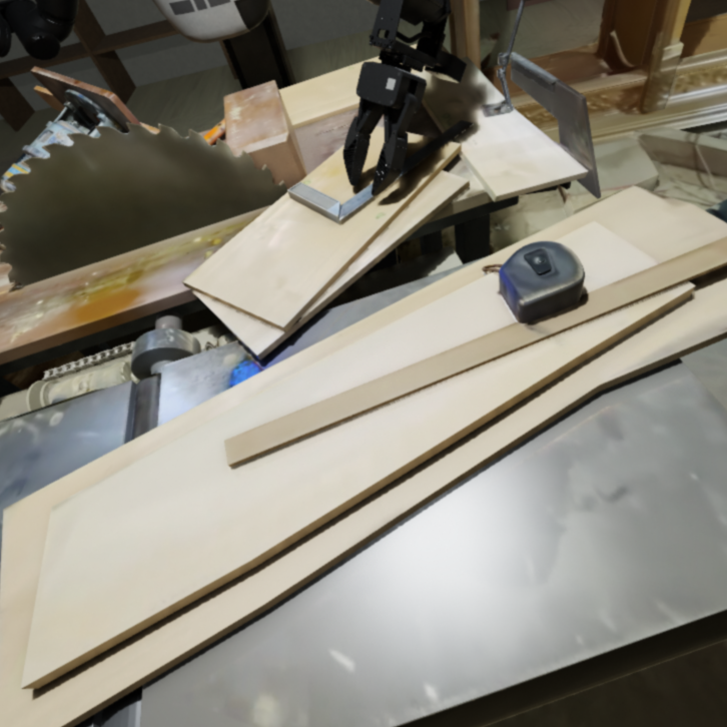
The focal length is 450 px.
the circular saw blade at (212, 184) / pixel (349, 205) distance (cm) = 24
the steel square at (295, 191) depth from viewpoint (cm) = 71
the long board at (152, 504) observed depth (cm) = 48
measured depth of the light plywood board at (444, 185) (cm) = 68
d(the light plywood board at (444, 185), the long board at (152, 504)) (cm) = 58
viewer distance to the thin wooden lath at (372, 397) (cm) = 48
